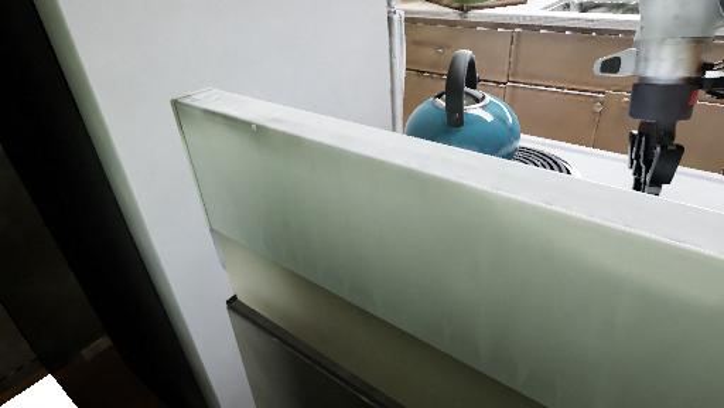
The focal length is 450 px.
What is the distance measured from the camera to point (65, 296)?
5.032 ft

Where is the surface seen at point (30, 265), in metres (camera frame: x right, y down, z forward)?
(-1.055, 0.196, 1.419)

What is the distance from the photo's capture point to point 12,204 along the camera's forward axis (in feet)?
4.372

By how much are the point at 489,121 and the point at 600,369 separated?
1.619ft

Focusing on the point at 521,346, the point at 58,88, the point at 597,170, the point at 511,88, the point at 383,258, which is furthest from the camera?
the point at 511,88

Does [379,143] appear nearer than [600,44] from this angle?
Yes

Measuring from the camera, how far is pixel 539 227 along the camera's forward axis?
25.4 centimetres

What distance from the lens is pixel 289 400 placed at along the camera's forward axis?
598 millimetres

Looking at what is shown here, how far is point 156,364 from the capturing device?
3.879 feet

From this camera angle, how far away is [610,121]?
1.789 metres

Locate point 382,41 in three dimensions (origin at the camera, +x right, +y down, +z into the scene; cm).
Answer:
(4.8, -38.3, 105.4)

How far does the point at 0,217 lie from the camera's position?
131.9 centimetres

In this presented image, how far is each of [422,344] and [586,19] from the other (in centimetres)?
172.1

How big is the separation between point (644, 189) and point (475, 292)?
1.493 ft

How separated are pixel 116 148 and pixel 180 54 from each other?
0.553ft

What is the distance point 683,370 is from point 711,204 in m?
0.559

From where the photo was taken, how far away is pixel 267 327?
1.828 ft

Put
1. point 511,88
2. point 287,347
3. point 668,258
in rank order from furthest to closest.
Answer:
point 511,88
point 287,347
point 668,258

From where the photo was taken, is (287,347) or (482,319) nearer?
(482,319)

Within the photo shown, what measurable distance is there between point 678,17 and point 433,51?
1.677 meters

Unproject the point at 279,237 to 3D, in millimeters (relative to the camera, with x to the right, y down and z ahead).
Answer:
(-83, 33, 445)

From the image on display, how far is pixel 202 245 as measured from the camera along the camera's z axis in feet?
2.663

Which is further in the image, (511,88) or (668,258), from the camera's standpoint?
(511,88)
